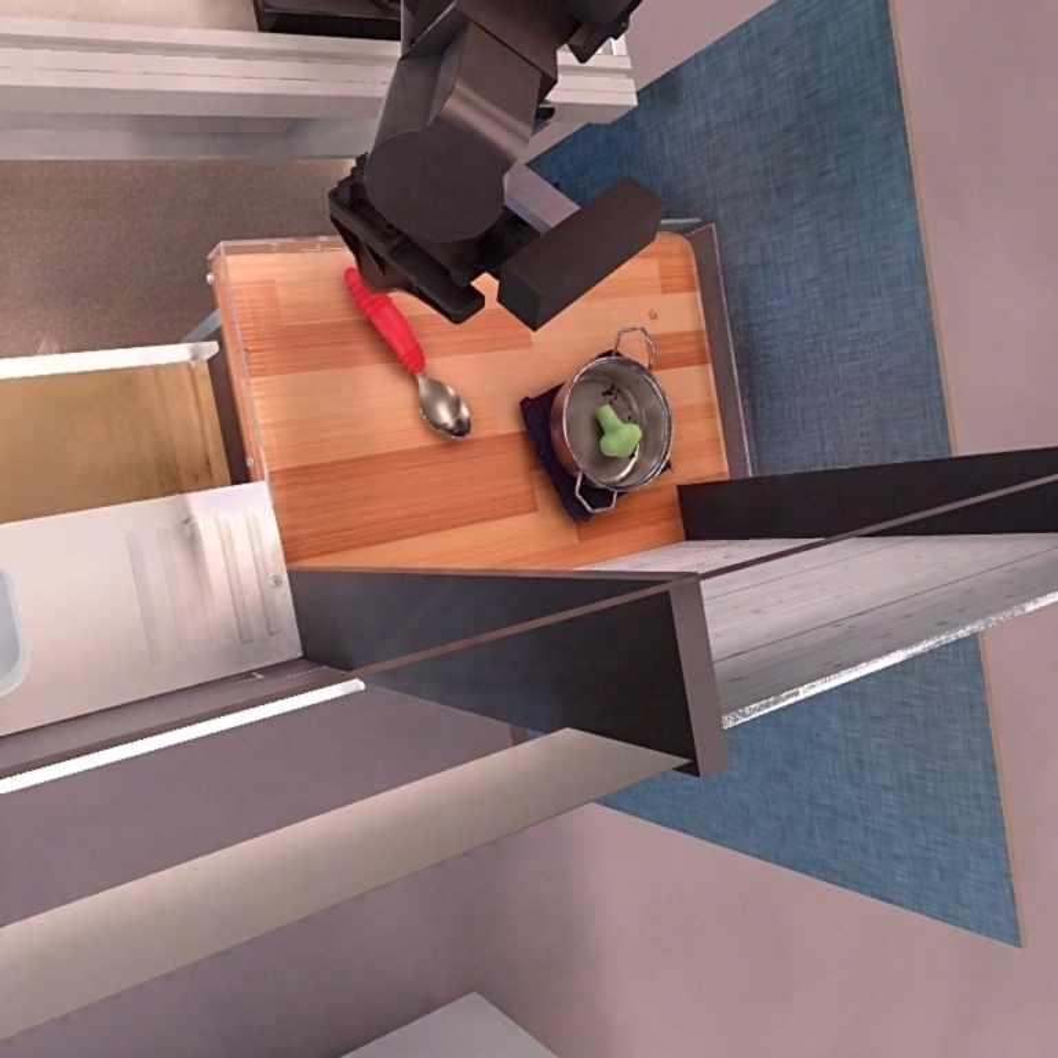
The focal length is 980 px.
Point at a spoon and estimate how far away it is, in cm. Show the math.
Location: (455, 411)
Edge pixels: (349, 267), (462, 438)
Span in the image = sqrt((462 - 349)**2 + (438 - 267)**2) = 205 px
Real span ~ 13.5 cm
Distance = focal length * real span / span in the image = 980 * 13.5 / 205 = 64.5 cm
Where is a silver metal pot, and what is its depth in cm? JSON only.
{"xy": [590, 460], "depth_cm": 73.4}
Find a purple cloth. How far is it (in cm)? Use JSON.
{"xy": [537, 411], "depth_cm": 71.4}
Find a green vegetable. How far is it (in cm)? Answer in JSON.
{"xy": [612, 442], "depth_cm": 71.5}
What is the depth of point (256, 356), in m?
0.620
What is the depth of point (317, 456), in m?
0.638
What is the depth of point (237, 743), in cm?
111.5
